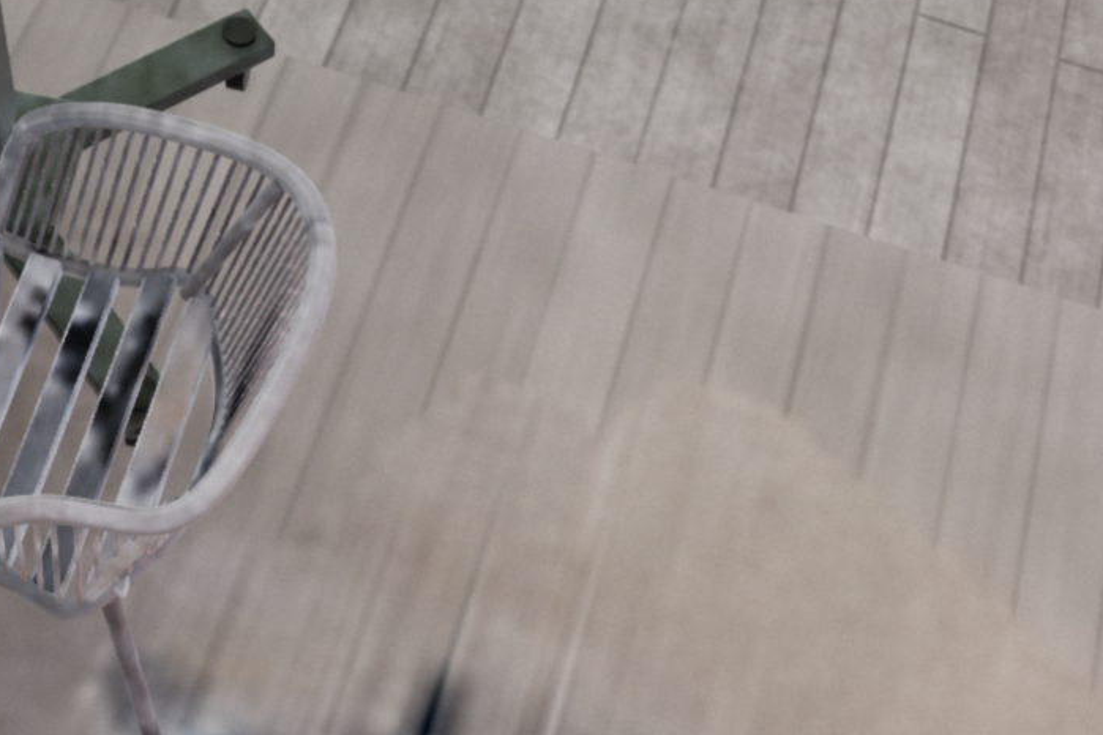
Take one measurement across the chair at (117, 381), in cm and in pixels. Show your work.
True span ~ 62.0 cm
Edge pixels: (8, 589), (246, 137)
Span in pixels = sqrt((246 - 8)**2 + (589 - 137)**2) = 511 px
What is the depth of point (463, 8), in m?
3.46
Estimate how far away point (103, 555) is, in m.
2.38
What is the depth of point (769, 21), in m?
3.56
